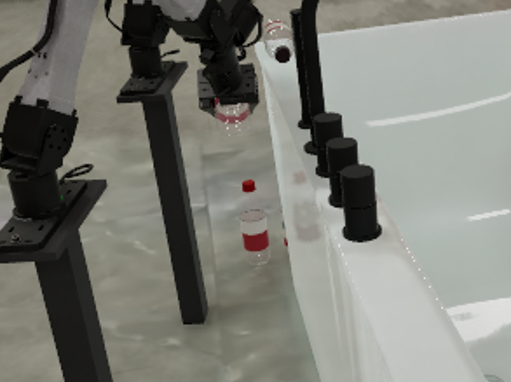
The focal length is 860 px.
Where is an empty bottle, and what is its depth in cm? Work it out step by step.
Location: (248, 208)
Edges: (247, 179), (259, 265)
Apparent size = √((259 - 247)² + (265 - 179)²) = 87 px
Actual size ≈ 22.5 cm
Distance from the camera = focal length · actual size / apparent size = 860 · 22.5 / 87 = 222.4 cm
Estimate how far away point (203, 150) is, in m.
2.953
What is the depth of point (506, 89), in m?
2.060
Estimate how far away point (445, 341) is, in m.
0.850
